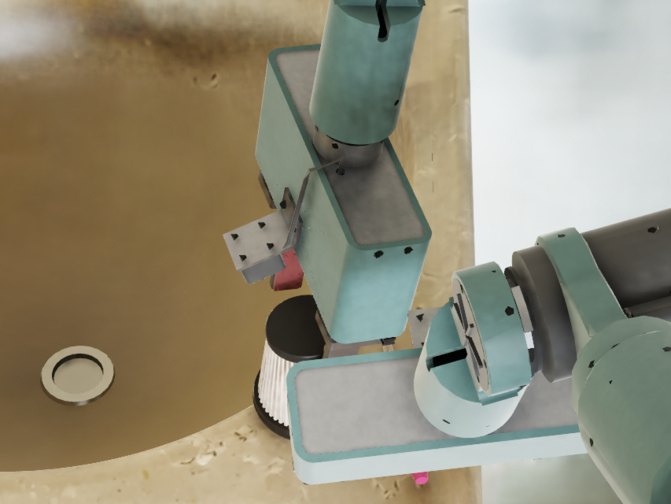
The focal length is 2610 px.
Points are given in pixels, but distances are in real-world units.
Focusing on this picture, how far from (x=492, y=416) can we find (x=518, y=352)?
0.295 ft

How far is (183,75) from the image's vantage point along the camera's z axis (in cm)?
185.4

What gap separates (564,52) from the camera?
2061mm

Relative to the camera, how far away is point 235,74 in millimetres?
1837

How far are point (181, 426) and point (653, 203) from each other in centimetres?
59.6

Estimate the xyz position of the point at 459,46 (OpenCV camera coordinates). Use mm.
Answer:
(80, -133, 1688)

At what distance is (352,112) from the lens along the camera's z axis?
1329mm

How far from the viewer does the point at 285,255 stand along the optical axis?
1485 mm

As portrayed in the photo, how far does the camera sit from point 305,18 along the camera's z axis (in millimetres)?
1781

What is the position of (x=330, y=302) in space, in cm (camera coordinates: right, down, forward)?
(-0.2, 2.7, 136.6)

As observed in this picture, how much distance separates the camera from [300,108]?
138.9 cm

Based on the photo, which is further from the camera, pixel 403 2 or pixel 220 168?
pixel 220 168

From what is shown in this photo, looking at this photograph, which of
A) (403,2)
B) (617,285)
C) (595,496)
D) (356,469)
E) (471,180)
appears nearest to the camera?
(617,285)

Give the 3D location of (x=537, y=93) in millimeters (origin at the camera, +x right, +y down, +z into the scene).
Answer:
(162, -127, 2096)

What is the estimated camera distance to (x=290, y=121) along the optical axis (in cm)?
138.9

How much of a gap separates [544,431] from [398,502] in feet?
1.073

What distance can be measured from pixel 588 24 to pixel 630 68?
2.39 inches

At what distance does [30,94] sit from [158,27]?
0.106 metres

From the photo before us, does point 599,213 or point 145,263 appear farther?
point 599,213

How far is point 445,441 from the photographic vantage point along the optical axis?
115.3 centimetres

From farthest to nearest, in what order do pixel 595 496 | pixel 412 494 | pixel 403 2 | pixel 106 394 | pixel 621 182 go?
pixel 595 496 → pixel 621 182 → pixel 106 394 → pixel 412 494 → pixel 403 2

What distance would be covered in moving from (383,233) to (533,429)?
207 mm

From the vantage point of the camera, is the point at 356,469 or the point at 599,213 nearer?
the point at 356,469
